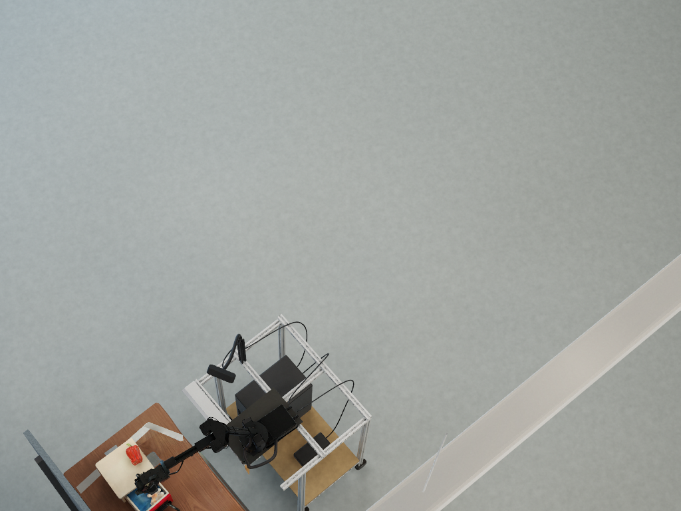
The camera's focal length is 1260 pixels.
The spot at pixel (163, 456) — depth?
433 cm.
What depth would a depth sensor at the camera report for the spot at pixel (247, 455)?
433 cm.
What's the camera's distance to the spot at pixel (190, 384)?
443 cm.
